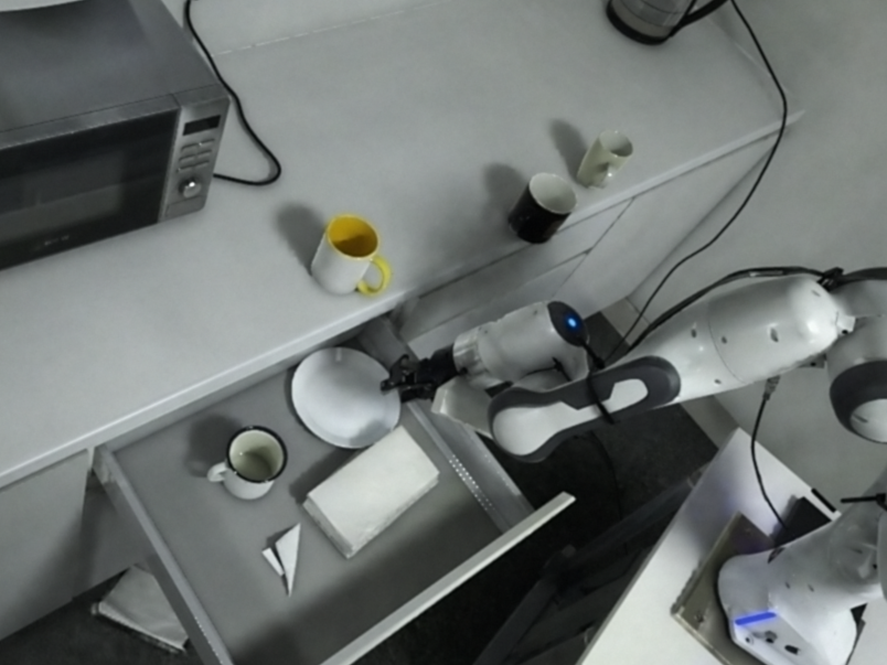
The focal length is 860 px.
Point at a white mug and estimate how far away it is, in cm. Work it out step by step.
Position in the image: (344, 269)
Edge pixels: (349, 292), (353, 216)
Span in pixels = √((353 - 349)² + (292 - 216)²) = 76 px
Real span ≈ 11.7 cm
Depth = focal length × real span / span in pixels = 860 × 11.7 / 76 = 132.4 cm
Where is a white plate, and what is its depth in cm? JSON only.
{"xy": [353, 420], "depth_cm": 143.0}
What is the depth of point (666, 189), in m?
1.833
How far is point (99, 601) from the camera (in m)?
1.837
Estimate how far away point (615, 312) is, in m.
2.662
